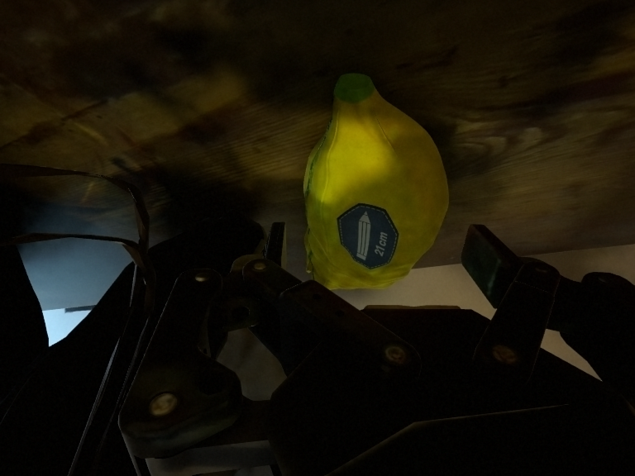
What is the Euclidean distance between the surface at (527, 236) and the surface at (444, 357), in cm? Straight line: 25.1 cm.
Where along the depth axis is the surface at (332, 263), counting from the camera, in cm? Somewhere near 22.0 cm.
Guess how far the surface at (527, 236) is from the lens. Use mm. It's roughly 290 mm from the lens.
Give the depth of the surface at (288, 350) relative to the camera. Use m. Close to 0.107 m.
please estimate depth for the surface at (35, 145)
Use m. About 0.186 m from the camera.
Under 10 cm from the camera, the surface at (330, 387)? Yes
